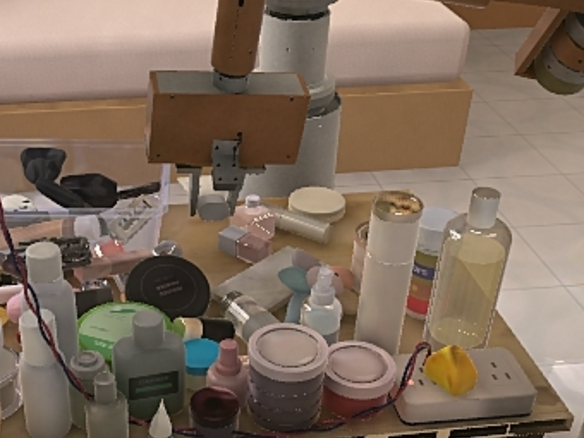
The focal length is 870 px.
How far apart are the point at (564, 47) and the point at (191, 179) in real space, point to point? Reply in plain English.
The 3D distance between the point at (564, 47) and the point at (191, 179) comes to 382 millimetres.
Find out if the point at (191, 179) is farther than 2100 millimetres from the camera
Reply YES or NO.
NO
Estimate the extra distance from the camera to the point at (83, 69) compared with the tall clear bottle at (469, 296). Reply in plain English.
The camera's distance to the point at (83, 69) is greater than its distance to the tall clear bottle at (469, 296) by 1627 millimetres.
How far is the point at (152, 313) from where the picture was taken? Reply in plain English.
From the viewpoint of this photo, the point at (152, 313) is 757 millimetres away.
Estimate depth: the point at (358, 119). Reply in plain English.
The distance between the camera and the point at (358, 119) comes out to 2758 millimetres.
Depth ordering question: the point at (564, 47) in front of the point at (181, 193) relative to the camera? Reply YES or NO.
YES
